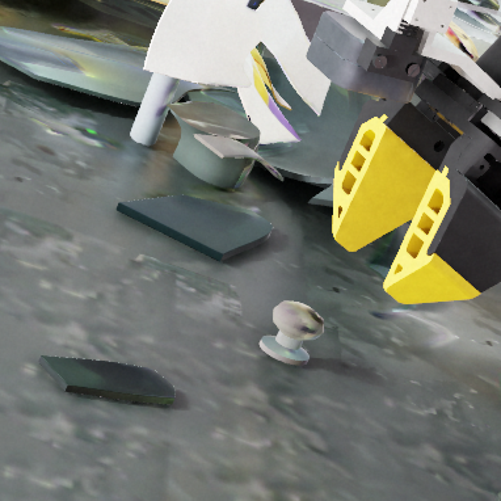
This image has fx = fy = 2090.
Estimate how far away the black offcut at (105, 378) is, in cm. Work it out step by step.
True size ≈ 6.1 cm
Opposite edges: (45, 370), (174, 388)
Apparent size = √((174 - 45)² + (388 - 370)²) = 130 px
Distance = focal length · true size / apparent size = 2090 · 6.1 / 130 = 98.1 cm
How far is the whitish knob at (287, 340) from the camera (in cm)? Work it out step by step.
True size ≈ 3.0 cm
Opposite edges: (278, 360), (306, 305)
Apparent size = √((306 - 278)² + (360 - 305)²) = 62 px
Distance = focal length · true size / apparent size = 2090 · 3.0 / 62 = 101.1 cm
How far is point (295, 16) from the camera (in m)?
1.260
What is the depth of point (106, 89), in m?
1.238
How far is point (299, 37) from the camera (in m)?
1.271
